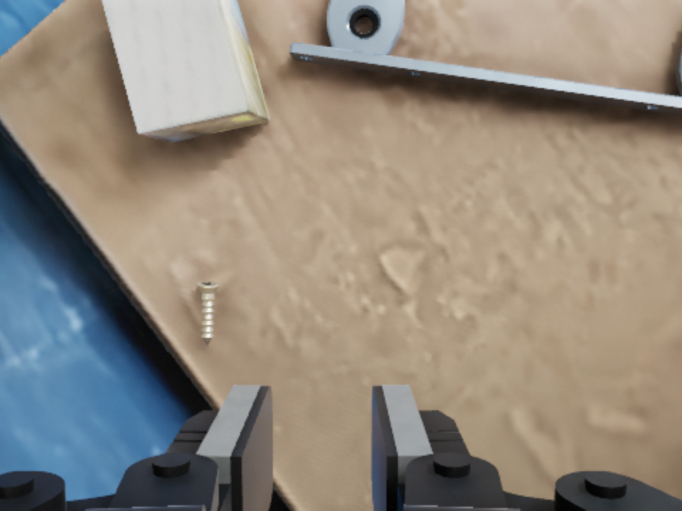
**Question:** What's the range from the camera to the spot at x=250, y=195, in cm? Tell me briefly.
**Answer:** It's roughly 23.2 centimeters from the lens.

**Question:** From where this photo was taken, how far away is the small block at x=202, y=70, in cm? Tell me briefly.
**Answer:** Roughly 21.1 centimeters.

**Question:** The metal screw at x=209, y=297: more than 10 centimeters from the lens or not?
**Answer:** Yes

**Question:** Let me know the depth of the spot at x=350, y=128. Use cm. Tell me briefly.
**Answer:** About 22.8 centimeters.

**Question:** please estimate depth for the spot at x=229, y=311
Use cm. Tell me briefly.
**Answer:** The camera is 23.5 centimeters from the spot at x=229, y=311.

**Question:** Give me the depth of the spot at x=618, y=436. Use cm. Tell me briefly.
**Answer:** It's about 22.4 centimeters away.

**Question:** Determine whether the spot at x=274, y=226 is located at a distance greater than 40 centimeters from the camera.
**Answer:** No

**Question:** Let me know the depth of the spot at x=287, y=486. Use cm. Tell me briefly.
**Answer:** The spot at x=287, y=486 sits about 23.6 centimeters away.

